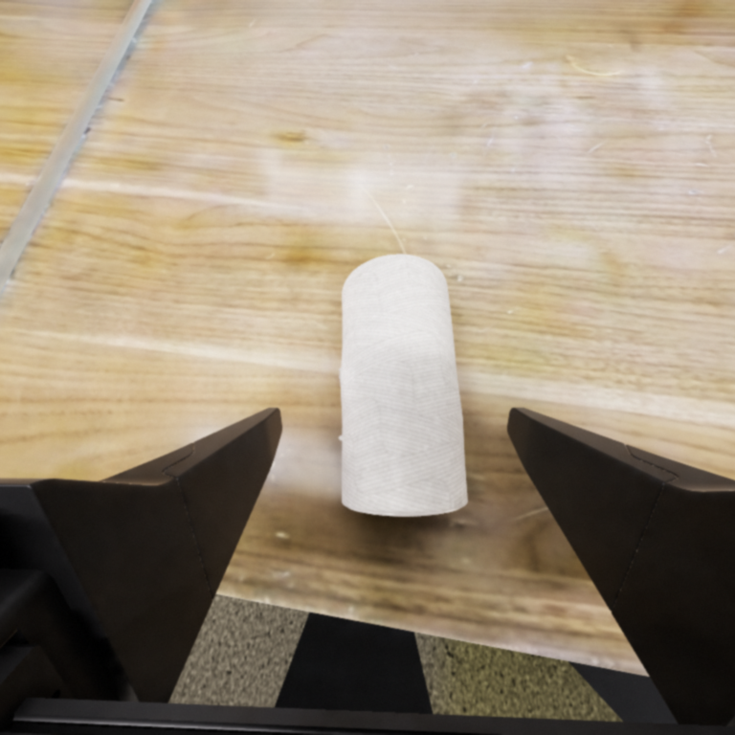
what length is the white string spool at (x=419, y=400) Roughly 9.5cm
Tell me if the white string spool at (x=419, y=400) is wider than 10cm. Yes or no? No
